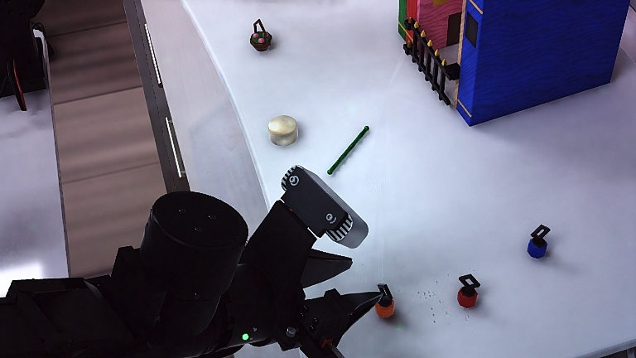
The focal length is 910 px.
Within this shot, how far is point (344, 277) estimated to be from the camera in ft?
2.667

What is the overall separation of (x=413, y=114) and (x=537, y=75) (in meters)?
0.133

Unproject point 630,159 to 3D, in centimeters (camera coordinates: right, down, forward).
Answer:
(31.0, -1.9, 89.8)

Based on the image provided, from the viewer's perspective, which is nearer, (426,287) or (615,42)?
(426,287)

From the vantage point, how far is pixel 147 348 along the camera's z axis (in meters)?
0.555

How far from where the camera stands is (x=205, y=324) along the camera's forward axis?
1.949 feet

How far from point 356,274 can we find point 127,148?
54.63 inches

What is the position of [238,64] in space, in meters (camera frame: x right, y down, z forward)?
(-0.091, -0.130, 1.026)

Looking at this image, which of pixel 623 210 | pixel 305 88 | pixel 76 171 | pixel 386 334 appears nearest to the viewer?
pixel 386 334

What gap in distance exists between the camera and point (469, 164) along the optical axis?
2.961ft

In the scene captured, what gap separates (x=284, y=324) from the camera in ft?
2.108

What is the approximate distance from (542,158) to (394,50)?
226 millimetres

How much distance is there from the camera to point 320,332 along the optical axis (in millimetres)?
637

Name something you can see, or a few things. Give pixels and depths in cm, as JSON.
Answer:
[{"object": "drawer", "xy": [174, 147], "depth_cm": 152.1}, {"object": "red barrel-shaped ornament", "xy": [469, 297], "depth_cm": 77.2}, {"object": "blue barrel-shaped ornament", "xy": [540, 247], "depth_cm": 80.6}, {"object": "gate", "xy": [435, 84], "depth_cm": 96.5}, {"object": "basket", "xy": [258, 40], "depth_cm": 102.8}, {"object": "orange lantern", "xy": [386, 307], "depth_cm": 76.9}]

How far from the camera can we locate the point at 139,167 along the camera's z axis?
2.063 meters

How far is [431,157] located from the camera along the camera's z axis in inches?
35.90

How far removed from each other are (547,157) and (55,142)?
54.2cm

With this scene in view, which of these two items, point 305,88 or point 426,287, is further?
point 305,88
